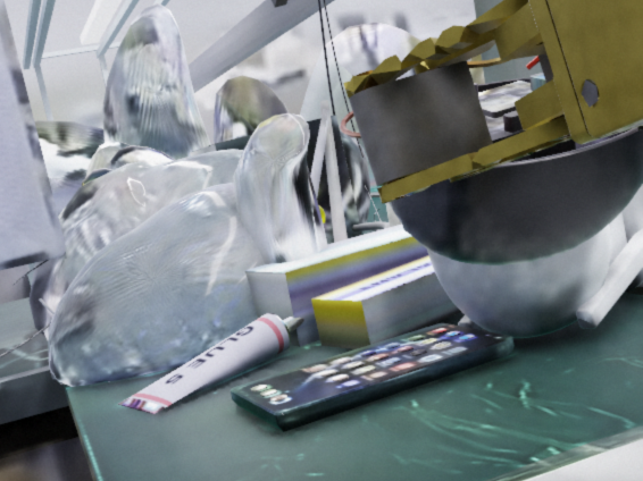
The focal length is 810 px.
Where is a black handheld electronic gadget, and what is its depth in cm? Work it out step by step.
Position in the image: (386, 371)
Edge pixels: (249, 412), (502, 333)
Size in pixels = √((502 - 249)² + (412 - 333)²) = 265 px
Physical size ≈ 16.9 cm
Distance from the camera = focal length · physical size / size in pixels = 810 · 16.9 / 265 = 51.7 cm
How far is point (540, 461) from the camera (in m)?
0.350
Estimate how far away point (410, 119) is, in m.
0.205
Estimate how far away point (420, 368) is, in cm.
48.0
